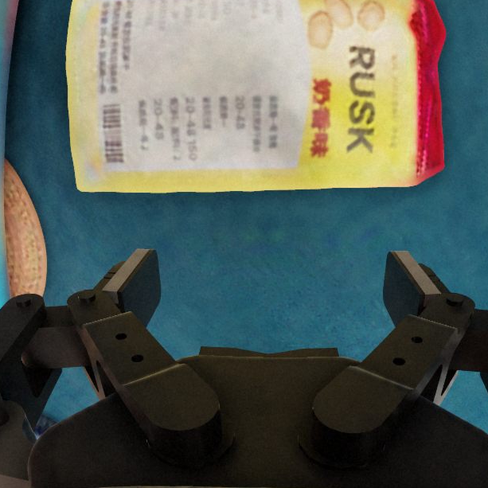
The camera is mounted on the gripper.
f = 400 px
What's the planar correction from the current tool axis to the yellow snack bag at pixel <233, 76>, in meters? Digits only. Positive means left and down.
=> (+0.016, -0.073)
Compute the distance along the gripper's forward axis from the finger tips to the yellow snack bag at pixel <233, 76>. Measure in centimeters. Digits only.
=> 2.5
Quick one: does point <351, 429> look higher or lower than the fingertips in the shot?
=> lower
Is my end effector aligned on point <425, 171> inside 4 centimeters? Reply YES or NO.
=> NO
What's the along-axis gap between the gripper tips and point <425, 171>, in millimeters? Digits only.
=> 57
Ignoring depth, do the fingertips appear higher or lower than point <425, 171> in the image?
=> lower
